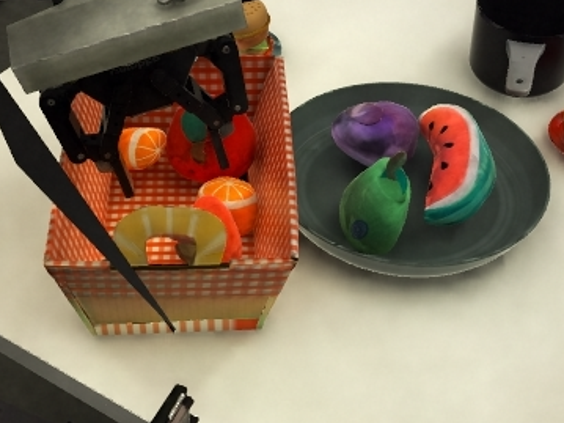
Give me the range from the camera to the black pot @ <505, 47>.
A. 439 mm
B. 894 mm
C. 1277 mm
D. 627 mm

B

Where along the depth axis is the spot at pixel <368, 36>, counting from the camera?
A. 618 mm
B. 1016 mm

B

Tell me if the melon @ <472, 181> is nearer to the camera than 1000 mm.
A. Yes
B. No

A

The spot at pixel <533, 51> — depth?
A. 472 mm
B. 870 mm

B

